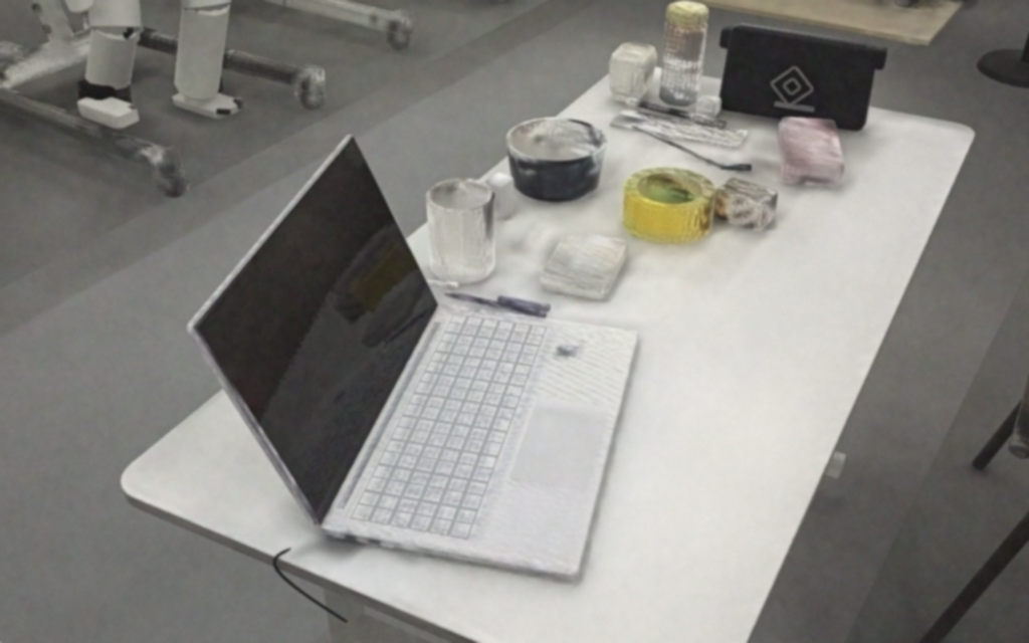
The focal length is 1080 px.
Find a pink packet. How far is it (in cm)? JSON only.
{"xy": [808, 149], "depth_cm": 152.6}
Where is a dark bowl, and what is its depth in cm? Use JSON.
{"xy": [553, 154], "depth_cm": 156.2}
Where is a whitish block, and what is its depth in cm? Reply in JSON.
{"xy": [569, 263], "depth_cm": 130.1}
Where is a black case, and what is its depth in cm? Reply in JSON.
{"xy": [841, 66], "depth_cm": 160.6}
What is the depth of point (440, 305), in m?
1.248
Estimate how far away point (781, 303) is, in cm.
127.7
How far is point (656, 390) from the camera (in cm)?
114.3
